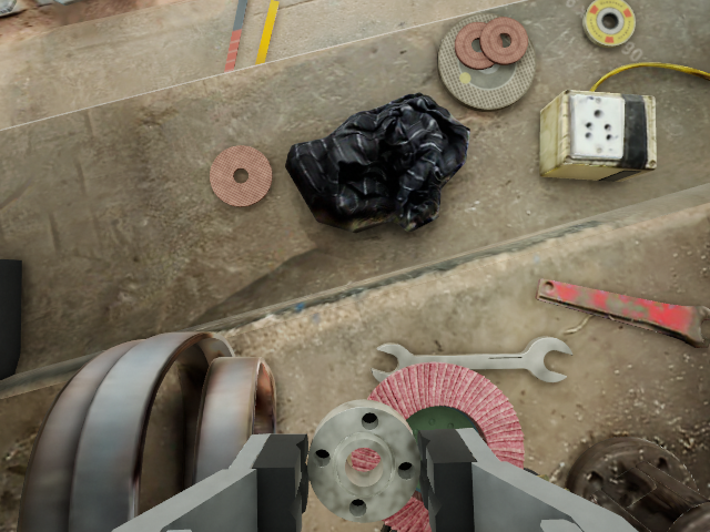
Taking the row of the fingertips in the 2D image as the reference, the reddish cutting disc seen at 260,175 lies above it.
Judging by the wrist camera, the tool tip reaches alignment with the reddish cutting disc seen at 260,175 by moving up.
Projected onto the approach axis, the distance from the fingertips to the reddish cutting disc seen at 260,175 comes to 22 cm.
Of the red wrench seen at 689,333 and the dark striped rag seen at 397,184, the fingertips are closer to the dark striped rag.
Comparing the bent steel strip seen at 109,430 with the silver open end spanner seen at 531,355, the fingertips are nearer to the bent steel strip.
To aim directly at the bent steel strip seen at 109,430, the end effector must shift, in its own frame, down.
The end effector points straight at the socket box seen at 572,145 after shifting 20 cm to the right and 17 cm up.
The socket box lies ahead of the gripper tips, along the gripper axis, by 18 cm.
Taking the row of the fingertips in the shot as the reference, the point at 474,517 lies below it.
